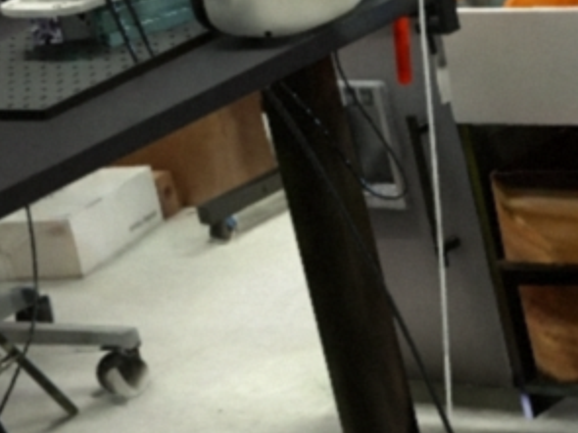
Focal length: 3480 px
the point at (120, 140) depth value = 3.53 m
the point at (537, 365) distance to camera = 4.49 m
line length the point at (120, 140) to the point at (537, 365) = 1.11 m
